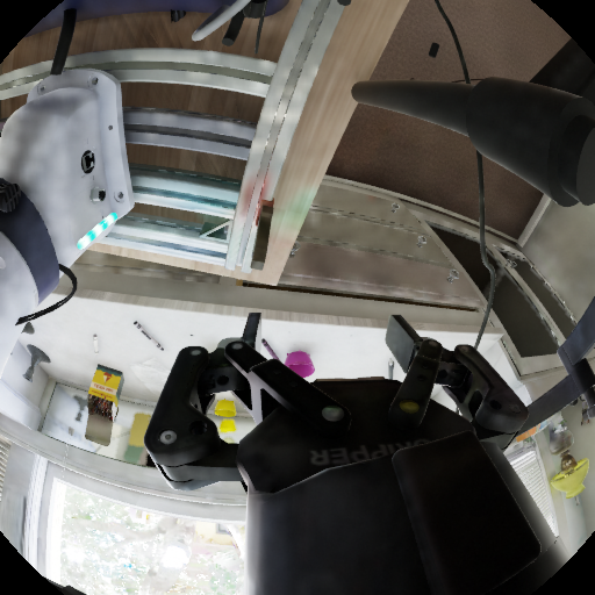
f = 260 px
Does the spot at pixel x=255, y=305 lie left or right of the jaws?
Left.

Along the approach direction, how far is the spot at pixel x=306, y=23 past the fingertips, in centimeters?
6.1cm.

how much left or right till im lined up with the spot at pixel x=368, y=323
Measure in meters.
0.124m right.

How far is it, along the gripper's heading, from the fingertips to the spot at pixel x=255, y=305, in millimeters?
275mm.

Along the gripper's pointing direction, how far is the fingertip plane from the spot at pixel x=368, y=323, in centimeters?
24.8cm.

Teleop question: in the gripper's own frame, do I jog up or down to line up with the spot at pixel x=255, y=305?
Down.

